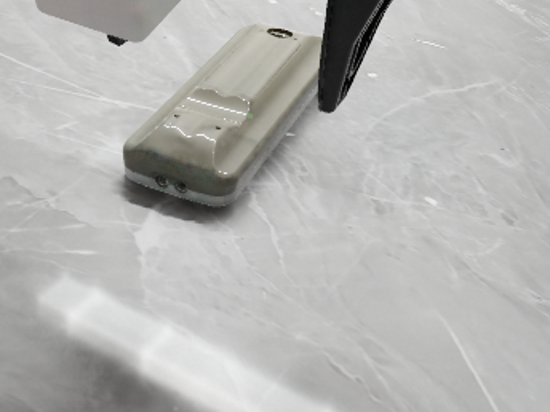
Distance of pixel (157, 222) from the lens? Around 14.1 in.
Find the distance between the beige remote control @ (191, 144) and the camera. Around 14.4 in.
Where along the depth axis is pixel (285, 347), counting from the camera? Around 12.3 in.
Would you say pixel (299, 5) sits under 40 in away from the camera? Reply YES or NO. YES.
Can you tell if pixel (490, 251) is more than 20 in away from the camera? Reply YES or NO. NO.
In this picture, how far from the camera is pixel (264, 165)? Around 15.6 in.
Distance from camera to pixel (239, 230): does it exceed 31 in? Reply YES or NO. NO.
